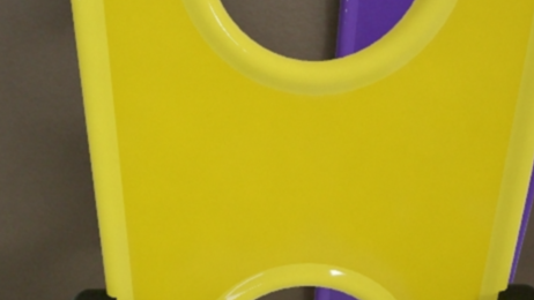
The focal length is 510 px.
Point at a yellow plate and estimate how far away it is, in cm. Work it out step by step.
Position in the image: (227, 200)
Opposite edges: (92, 170), (531, 170)
Size in the image = 531 - 92 = 439 px
Physical size ≈ 5.1 cm
Depth = focal length · physical size / size in the image = 510 · 5.1 / 439 = 5.9 cm
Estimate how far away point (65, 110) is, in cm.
11.8
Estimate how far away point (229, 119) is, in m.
0.058
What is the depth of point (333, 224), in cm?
6.3
